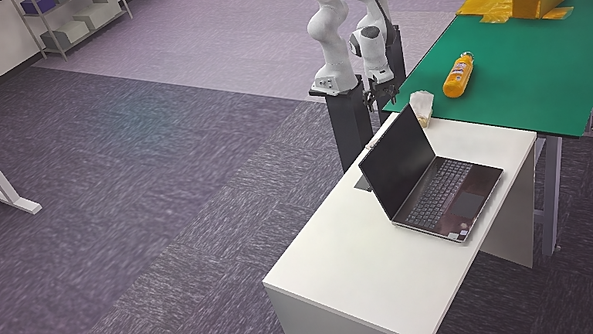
the tissue at pixel column 421, row 97 vs the dark grey laptop at pixel column 445, row 183 farther: The tissue.
the orange bottle at pixel column 453, row 80 camera range: 7.7 ft.
depth of point column 427, row 161: 6.7 ft.
point-to-point distance the orange bottle at pixel column 453, row 80–the tissue at pixel column 421, row 97: 0.5 ft.
point column 191, row 262 depth: 10.1 ft.
depth reading for point column 587, row 179: 9.3 ft.
point column 587, row 269 distance to camera: 8.0 ft.
